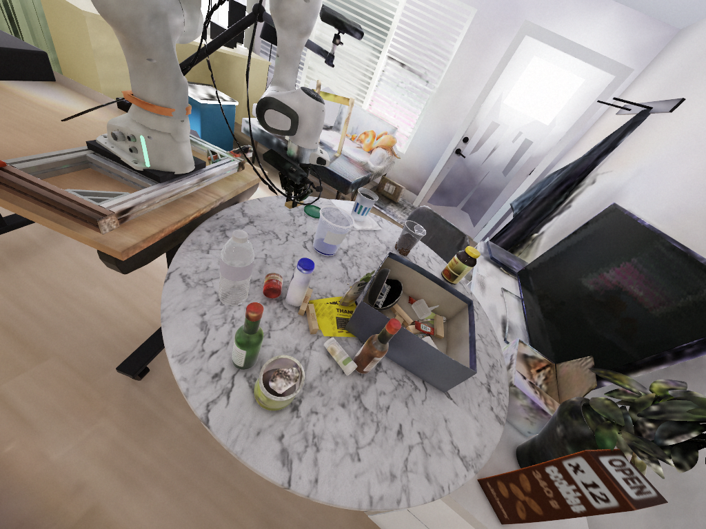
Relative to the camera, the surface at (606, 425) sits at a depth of 512 mm.
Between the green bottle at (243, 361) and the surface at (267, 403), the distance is 88 mm.
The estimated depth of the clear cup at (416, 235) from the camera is 957 mm.
